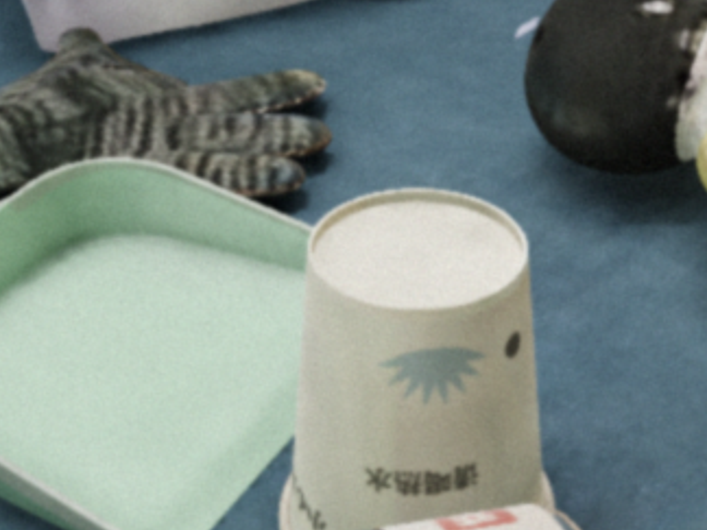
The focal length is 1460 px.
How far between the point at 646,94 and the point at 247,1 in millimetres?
230

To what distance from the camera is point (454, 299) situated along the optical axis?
0.321 meters

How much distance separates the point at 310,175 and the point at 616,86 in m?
0.119

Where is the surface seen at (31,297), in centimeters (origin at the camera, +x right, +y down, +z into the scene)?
(-10.4, 1.0, 47.0)

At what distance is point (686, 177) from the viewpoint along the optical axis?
0.529m

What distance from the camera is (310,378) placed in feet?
1.113

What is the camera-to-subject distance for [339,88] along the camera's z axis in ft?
1.947

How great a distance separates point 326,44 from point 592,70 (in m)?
0.173

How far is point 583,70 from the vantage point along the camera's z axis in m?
0.486

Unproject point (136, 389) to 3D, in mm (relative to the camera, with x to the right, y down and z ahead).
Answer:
(-64, 36, 430)

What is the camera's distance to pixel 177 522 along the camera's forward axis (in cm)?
38.5

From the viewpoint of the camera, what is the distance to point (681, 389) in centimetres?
43.0

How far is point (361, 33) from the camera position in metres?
0.636
